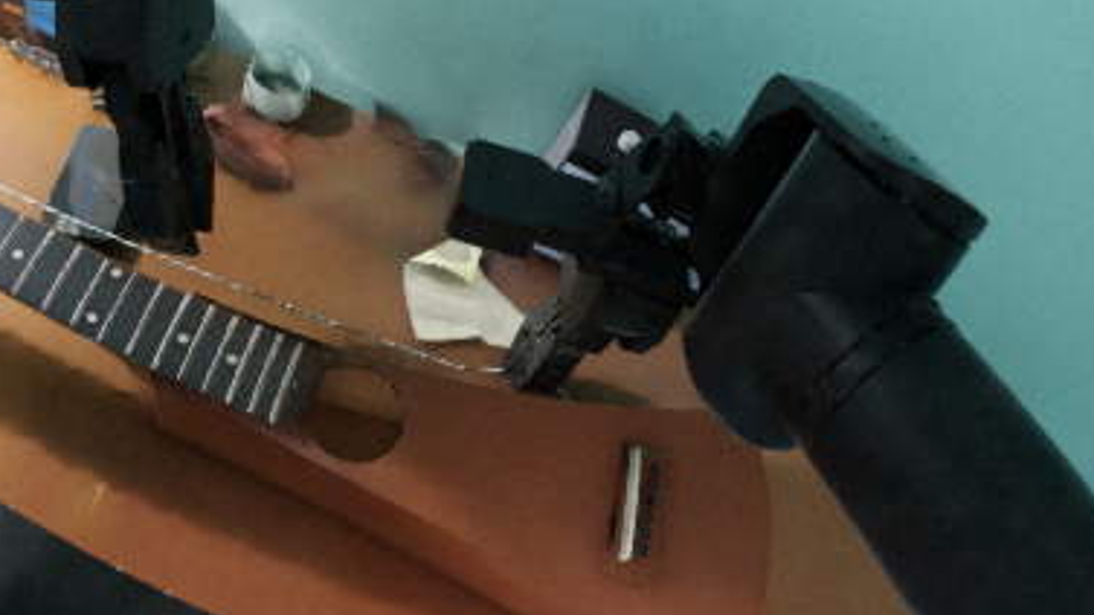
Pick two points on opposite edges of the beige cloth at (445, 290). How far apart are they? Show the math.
Physical span ≈ 8.5 cm
Edge pixels: (404, 286), (504, 297)
Span in the image = √((504 - 404)² + (297 - 286)²) = 101 px
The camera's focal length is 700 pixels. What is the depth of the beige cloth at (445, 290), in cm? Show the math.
Distance from the camera = focal length × physical span / span in the image = 700 × 8.5 / 101 = 58.9 cm
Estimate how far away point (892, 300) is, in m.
0.208
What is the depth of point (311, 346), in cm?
40.3
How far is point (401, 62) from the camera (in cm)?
60.3
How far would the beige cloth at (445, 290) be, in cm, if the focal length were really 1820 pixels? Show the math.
Distance from the camera = focal length × physical span / span in the image = 1820 × 8.5 / 101 = 153.2 cm
